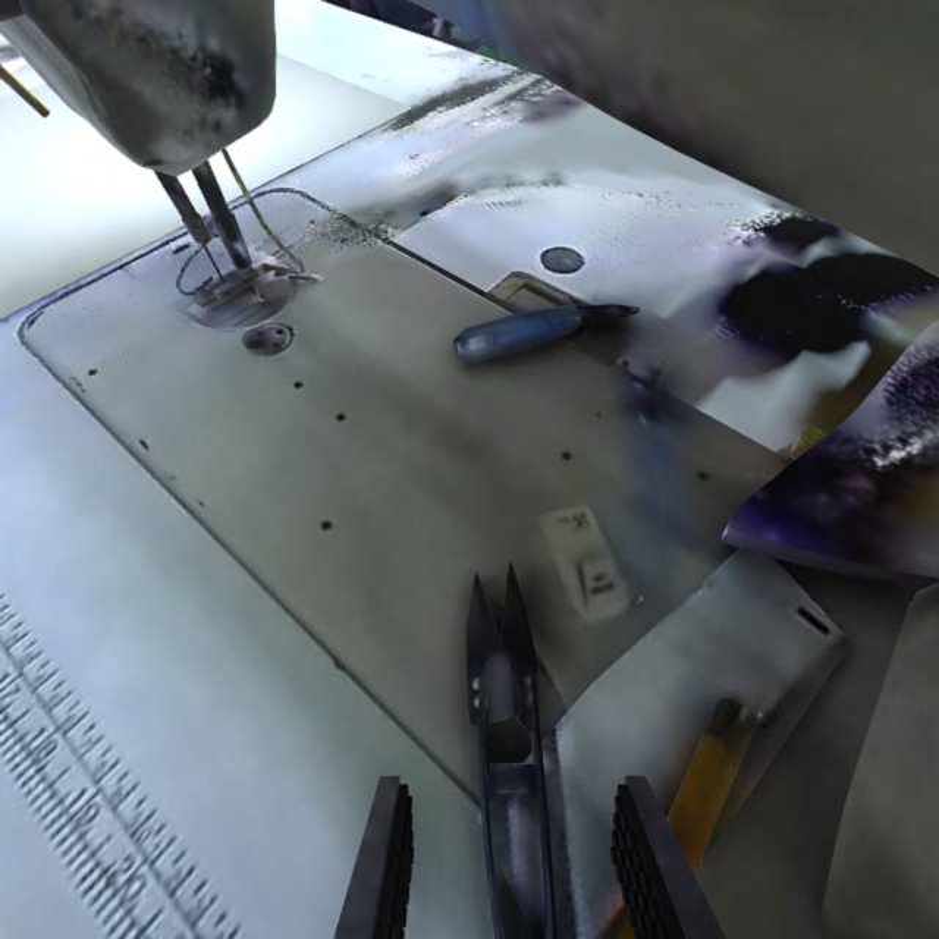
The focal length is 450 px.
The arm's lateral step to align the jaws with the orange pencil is six centimetres to the right.
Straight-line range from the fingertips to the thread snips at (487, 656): five centimetres.
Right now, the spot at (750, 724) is eight centimetres from the gripper tips.
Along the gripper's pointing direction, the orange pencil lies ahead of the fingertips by two centimetres.
